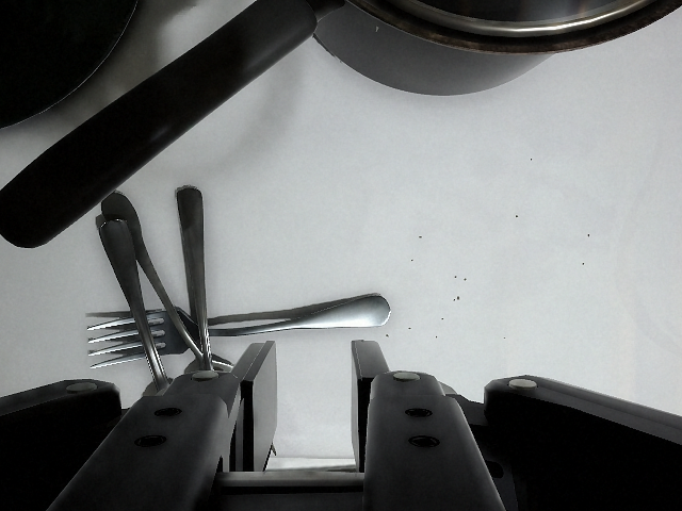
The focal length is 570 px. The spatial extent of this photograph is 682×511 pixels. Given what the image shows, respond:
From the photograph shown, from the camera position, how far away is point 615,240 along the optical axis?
34.5 centimetres

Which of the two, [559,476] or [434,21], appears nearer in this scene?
[559,476]

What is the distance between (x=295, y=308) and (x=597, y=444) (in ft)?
0.886

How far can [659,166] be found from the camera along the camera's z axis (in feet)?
1.132

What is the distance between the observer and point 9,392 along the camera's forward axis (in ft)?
1.096

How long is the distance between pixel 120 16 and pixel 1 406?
11.78 inches

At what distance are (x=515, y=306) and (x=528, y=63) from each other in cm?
14.1

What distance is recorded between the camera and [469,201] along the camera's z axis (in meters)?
0.342

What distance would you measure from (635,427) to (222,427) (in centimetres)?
5.2

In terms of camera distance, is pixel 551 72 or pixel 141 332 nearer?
pixel 141 332

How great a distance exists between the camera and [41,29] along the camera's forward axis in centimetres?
31.3

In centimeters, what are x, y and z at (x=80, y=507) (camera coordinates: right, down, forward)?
(-2.0, 2.0, 4.5)

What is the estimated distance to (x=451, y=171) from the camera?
341 mm

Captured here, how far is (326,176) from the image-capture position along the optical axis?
1.110 ft

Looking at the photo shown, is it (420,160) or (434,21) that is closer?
(434,21)

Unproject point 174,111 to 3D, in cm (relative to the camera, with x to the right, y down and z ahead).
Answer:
(-6.1, -5.3, 20.9)

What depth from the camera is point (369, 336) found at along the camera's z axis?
0.341m
